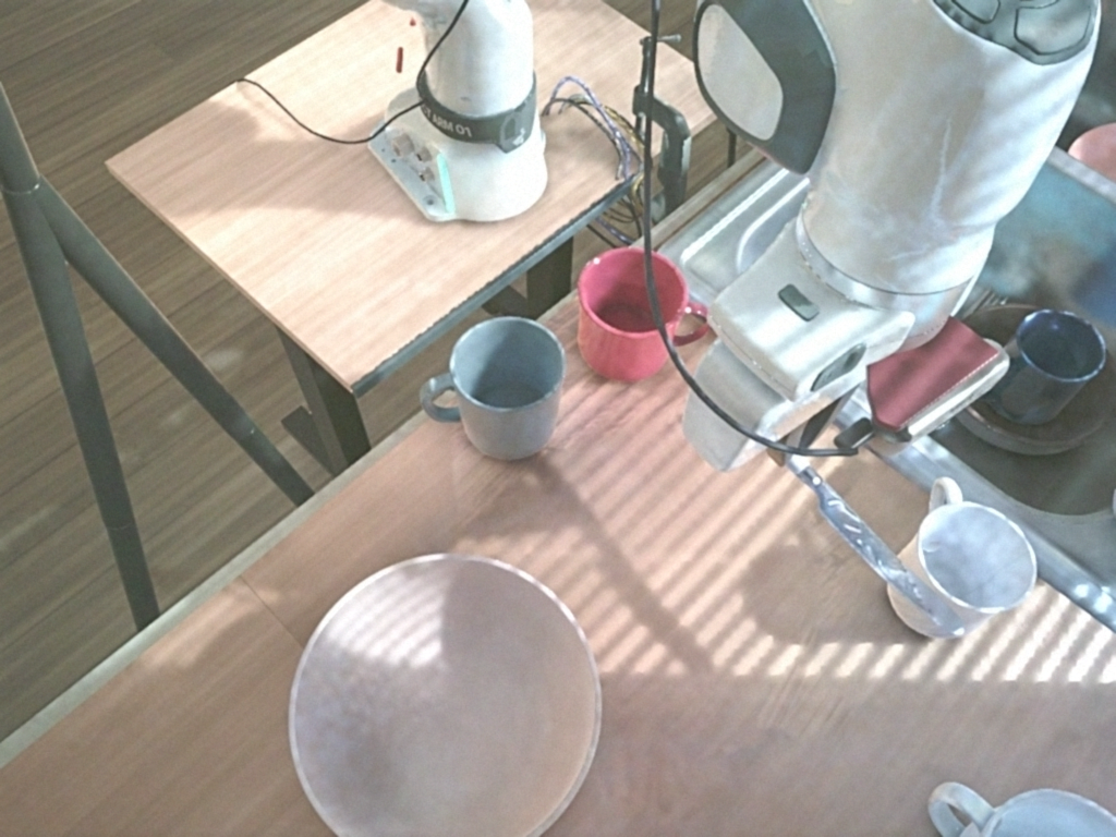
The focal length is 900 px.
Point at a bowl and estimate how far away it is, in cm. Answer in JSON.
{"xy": [451, 691], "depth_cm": 63.5}
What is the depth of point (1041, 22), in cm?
31.6
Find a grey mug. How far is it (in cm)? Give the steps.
Position in the image: (510, 398)
Edges: (469, 437), (542, 325)
Apparent size = √((542 - 469)² + (437 - 325)²) = 134 px
Physical size ≈ 10.7 cm
Depth = focal length × physical size / apparent size = 900 × 10.7 / 134 = 71.9 cm
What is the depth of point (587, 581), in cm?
69.0
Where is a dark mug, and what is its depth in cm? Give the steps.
Position in the image: (1067, 343)
Edges: (1011, 420), (1079, 317)
Apparent size = √((1079 - 1011)² + (420 - 317)²) = 123 px
Physical size ≈ 12.4 cm
Depth = focal length × physical size / apparent size = 900 × 12.4 / 123 = 90.7 cm
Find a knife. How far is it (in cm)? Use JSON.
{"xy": [874, 547], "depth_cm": 58.4}
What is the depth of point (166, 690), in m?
0.642
